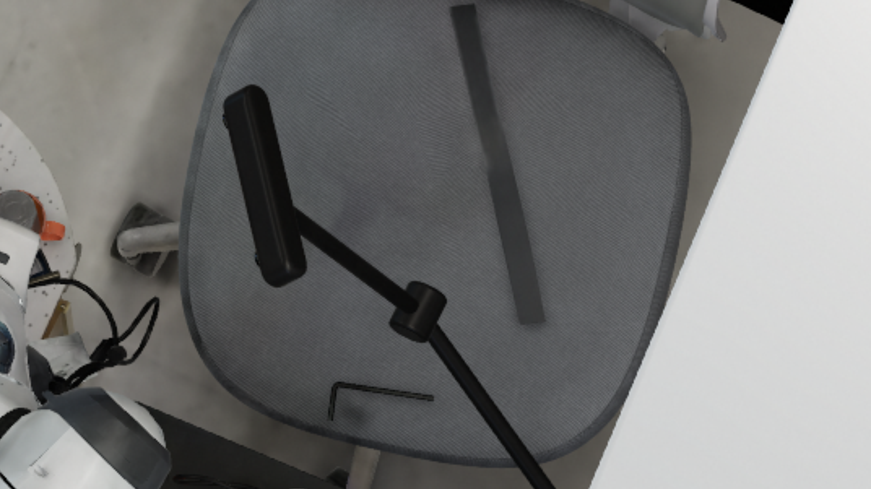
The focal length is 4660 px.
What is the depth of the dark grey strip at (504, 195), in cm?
470.3
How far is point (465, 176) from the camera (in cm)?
452.6
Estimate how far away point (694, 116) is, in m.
5.04
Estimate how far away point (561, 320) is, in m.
4.50
